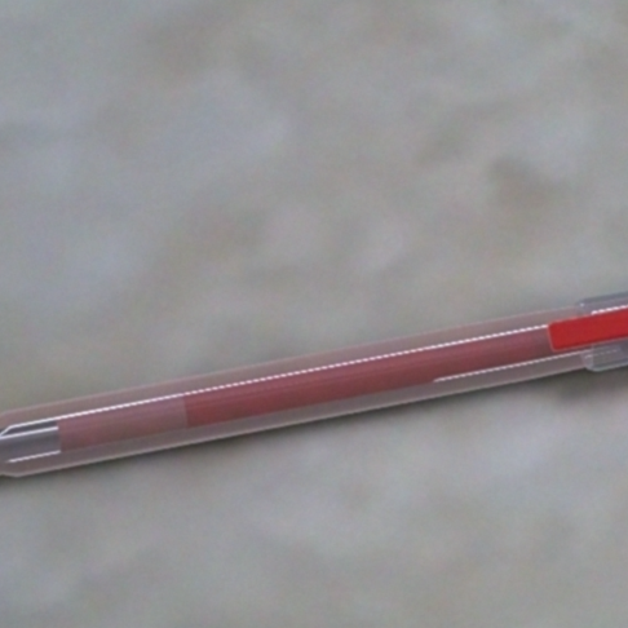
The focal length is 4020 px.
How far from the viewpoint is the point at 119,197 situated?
643mm

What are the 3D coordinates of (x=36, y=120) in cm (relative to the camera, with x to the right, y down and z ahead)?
(-4.5, -3.2, 65.8)

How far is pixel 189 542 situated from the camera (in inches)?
22.98

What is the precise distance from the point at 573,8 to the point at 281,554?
0.139 m

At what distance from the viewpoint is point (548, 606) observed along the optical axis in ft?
1.879

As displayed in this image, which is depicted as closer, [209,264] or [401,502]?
[401,502]

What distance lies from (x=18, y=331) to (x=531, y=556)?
0.301 ft

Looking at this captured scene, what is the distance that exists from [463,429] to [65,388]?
0.061 metres

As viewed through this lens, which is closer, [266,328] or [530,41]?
[266,328]

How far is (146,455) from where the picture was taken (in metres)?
0.598

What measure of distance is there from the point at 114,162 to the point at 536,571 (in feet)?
0.374

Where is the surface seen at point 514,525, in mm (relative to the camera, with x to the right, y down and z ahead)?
(29, 31, 585)

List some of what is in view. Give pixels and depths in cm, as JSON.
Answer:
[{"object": "red pen", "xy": [305, 383], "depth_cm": 59.5}]

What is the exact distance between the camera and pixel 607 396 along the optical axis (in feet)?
1.988

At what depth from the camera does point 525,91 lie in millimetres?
662

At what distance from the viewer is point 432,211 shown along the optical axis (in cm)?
63.9

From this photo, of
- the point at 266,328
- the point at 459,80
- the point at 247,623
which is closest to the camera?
the point at 247,623

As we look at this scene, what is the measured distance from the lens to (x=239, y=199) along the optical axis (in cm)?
64.2
